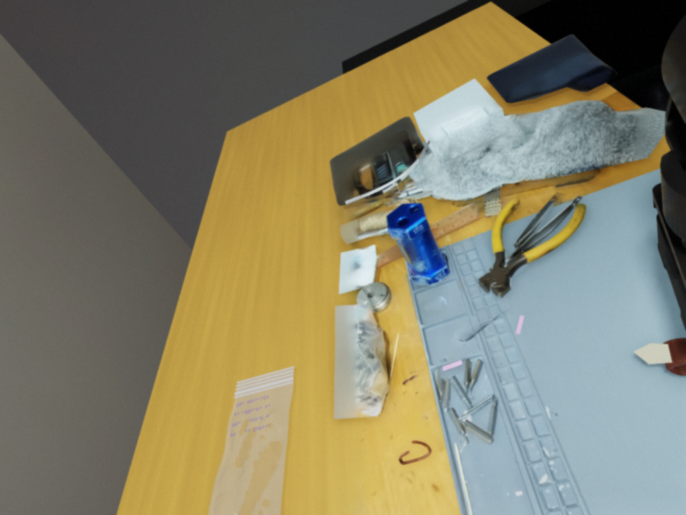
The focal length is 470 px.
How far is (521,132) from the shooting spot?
54.9 cm

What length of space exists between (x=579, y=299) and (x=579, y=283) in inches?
0.64

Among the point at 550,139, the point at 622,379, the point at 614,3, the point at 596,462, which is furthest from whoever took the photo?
the point at 614,3

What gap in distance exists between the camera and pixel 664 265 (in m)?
0.260

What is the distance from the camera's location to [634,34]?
1.608m

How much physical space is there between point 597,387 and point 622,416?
24mm

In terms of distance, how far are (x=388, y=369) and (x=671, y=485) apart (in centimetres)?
20.6

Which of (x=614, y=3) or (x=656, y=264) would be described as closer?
(x=656, y=264)

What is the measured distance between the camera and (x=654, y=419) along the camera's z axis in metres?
0.295

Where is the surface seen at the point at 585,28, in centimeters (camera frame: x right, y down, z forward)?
(82.9, -78.1, 158.9)

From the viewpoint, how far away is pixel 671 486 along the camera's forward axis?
26.8 centimetres

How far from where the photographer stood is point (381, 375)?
1.309ft

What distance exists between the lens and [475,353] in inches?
15.07

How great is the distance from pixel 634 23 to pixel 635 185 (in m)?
1.539

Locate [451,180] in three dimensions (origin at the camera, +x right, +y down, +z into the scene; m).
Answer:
(0.128, -0.090, 0.549)

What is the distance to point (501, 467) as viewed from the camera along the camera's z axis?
12.46 inches

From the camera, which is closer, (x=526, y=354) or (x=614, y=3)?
(x=526, y=354)
